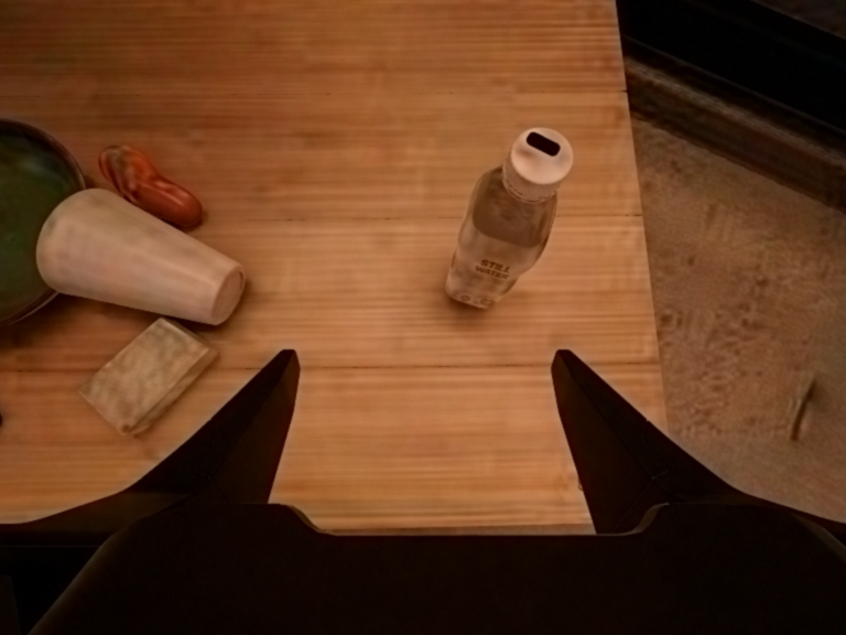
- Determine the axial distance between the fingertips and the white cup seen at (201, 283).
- About 17.7 centimeters.
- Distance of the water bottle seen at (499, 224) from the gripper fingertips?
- About 12.3 centimeters.
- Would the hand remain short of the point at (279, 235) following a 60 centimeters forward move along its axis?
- No.
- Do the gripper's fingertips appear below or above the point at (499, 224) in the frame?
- Below.
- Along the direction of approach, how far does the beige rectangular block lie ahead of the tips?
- About 13.9 centimeters.
